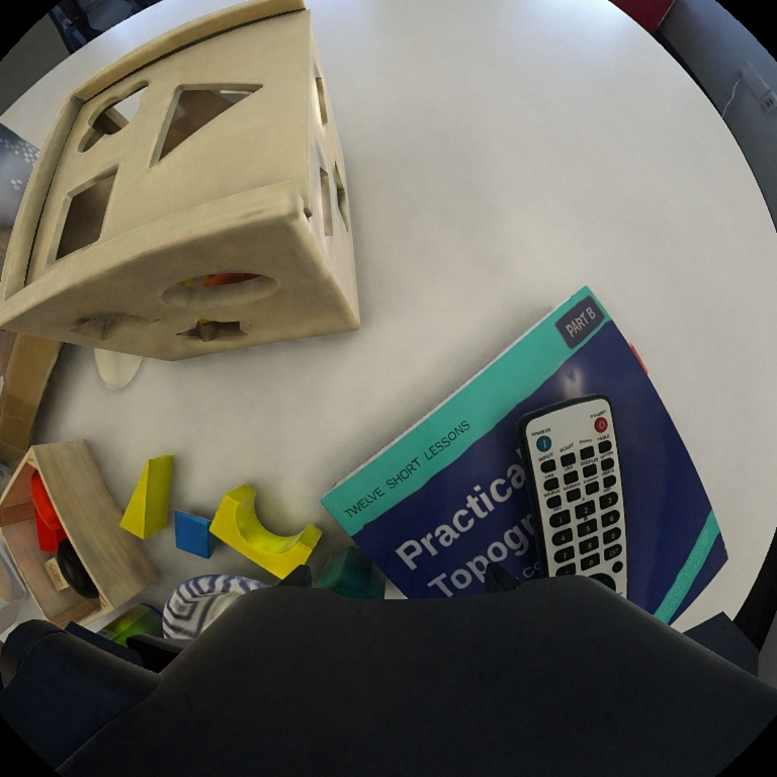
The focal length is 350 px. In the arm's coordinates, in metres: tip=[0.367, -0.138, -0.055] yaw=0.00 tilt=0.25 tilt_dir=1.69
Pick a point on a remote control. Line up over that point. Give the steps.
Remote control: at (588, 468)
Spot straight below the gripper: (399, 544)
Offset right in the picture ≈ 0.087 m
Offset up in the picture ≈ 0.040 m
Picture right, in the arm's axes = (cos(yaw), sin(yaw)) = (cos(0.00), sin(0.00)) = (1.000, 0.000)
Picture up, in the arm's axes = (-sin(yaw), cos(yaw)) = (0.000, 1.000)
Move = offset right × picture right + offset up × picture up = 0.087 × (1.000, 0.000) + 0.040 × (0.000, 1.000) = (0.087, 0.040) m
New position = tip + move = (0.367, -0.138) + (0.087, 0.040) = (0.454, -0.098) m
Length of the move = √(0.087² + 0.040²) = 0.096 m
Lined up already (within 0.02 m)? 0.096 ≥ 0.02, so no
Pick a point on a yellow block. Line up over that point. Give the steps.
Yellow block: at (280, 558)
Spot straight below the gripper: (399, 544)
Offset right in the picture ≈ -0.068 m
Offset up in the picture ≈ -0.019 m
Picture right, in the arm's axes = (cos(yaw), sin(yaw)) = (cos(0.00), sin(0.00)) = (1.000, 0.000)
Picture up, in the arm's axes = (-sin(yaw), cos(yaw)) = (0.000, 1.000)
Move = offset right × picture right + offset up × picture up = -0.068 × (1.000, 0.000) + (-0.019) × (0.000, 1.000) = (-0.068, -0.019) m
New position = tip + move = (0.367, -0.138) + (-0.068, -0.019) = (0.299, -0.157) m
Length of the move = √((-0.068)² + (-0.019)²) = 0.071 m
Lined up already (within 0.02 m)? 0.071 ≥ 0.02, so no
